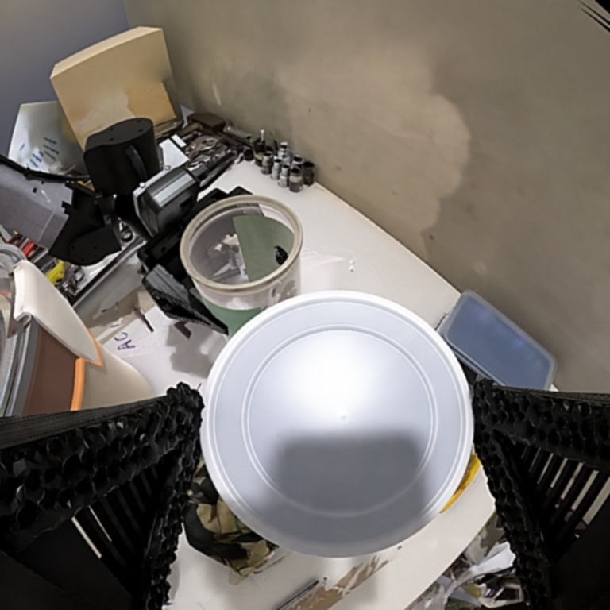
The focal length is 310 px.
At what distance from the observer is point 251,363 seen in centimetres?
9.7

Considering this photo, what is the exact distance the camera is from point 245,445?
8.4 cm

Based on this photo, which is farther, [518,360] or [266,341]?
[518,360]

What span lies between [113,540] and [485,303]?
0.390m

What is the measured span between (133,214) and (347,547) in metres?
0.321

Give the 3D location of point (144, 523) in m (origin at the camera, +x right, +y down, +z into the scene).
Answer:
(-0.037, 0.051, 0.053)

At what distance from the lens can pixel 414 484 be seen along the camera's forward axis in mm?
77

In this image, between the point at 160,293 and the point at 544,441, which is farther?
the point at 160,293

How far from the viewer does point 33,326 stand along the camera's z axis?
127 mm

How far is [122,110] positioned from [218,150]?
0.815 ft

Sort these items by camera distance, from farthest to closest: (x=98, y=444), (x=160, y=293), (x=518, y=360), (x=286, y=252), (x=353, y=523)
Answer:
1. (x=518, y=360)
2. (x=286, y=252)
3. (x=160, y=293)
4. (x=353, y=523)
5. (x=98, y=444)

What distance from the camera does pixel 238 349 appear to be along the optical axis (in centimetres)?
9.9

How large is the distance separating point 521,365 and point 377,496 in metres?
0.313

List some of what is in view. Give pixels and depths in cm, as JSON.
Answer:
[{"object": "white plastic lid", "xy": [321, 384], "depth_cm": 9.3}, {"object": "clear plastic jar", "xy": [239, 244], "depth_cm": 26.8}]

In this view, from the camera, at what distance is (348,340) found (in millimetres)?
101

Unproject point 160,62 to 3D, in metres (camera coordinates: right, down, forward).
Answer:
(-0.298, -0.499, 0.447)

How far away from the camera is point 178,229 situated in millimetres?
253

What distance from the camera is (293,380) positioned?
94mm
